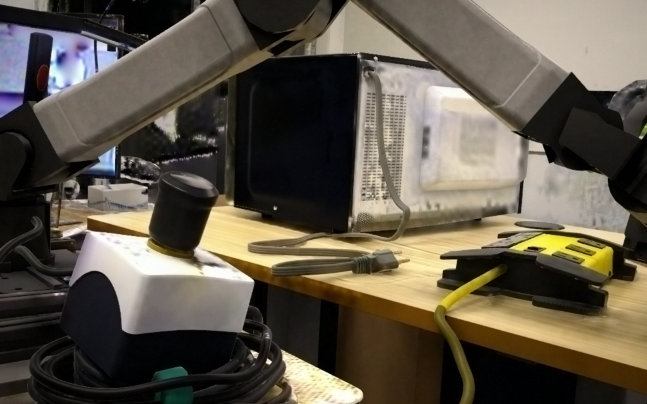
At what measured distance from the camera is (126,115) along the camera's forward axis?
1.902 feet

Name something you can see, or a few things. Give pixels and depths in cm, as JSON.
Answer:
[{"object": "gray power cord", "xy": [268, 247], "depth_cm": 85.1}, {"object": "emergency stop button box", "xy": [123, 326], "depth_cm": 36.2}, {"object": "yellow power strip", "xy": [552, 273], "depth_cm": 67.8}, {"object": "yellow power cord", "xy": [440, 320], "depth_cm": 60.9}]

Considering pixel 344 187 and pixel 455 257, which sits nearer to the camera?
pixel 455 257

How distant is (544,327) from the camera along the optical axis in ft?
1.977

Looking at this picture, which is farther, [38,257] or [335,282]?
[335,282]

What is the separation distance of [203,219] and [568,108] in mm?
288

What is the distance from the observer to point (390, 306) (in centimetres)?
66.9

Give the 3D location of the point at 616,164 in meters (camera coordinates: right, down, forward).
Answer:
(0.214, -0.027, 0.509)

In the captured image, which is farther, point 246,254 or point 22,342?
point 246,254

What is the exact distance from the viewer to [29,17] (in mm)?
935

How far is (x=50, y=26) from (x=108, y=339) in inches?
28.14

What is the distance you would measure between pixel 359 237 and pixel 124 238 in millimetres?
625

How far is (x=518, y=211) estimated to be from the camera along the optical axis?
123.6 cm

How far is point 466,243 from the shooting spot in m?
1.006

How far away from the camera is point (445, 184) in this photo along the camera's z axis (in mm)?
1057

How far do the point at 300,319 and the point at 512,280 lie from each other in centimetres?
59.2

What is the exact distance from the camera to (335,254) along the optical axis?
0.860 meters

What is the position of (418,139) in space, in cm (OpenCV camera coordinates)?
(14.0, -9.2, 103.0)
